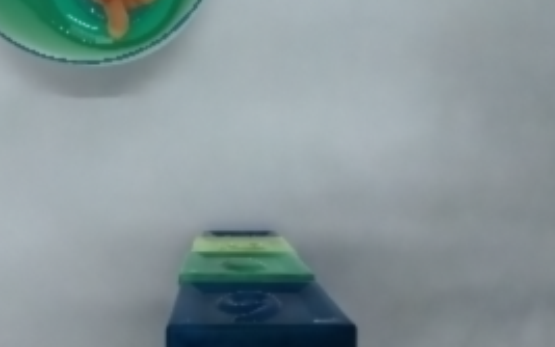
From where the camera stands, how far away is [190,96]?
0.339 metres

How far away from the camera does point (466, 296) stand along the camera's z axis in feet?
1.212

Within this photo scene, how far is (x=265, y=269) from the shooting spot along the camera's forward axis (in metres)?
0.205

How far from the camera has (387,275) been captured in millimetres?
361

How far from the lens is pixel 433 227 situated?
365 millimetres

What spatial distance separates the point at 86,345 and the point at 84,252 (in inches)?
2.75

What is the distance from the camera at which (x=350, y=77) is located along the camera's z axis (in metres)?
0.355

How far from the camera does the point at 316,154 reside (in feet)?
1.156

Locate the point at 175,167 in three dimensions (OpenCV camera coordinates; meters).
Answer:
(-0.076, -0.003, 0.338)

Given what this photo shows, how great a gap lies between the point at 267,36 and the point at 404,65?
10.0 cm

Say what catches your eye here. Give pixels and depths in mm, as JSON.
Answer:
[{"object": "green cube", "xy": [223, 267], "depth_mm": 207}]

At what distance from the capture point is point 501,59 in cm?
37.0

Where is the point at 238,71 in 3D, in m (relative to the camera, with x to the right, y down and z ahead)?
(-0.031, -0.071, 0.344)
